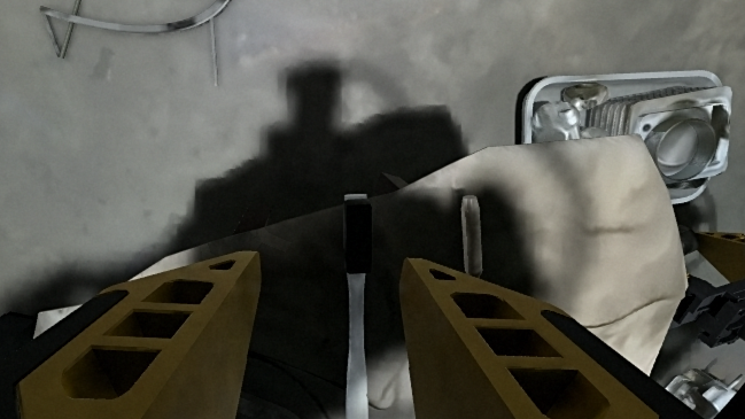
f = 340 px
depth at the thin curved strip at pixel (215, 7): 405 mm
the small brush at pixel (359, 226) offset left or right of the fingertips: 11 mm right
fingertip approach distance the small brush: 33 mm
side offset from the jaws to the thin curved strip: 140 mm left
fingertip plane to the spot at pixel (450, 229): 47 mm
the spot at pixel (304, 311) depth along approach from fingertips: 27 mm
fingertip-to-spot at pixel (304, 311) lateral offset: 11 mm left
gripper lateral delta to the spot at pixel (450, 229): 52 mm right
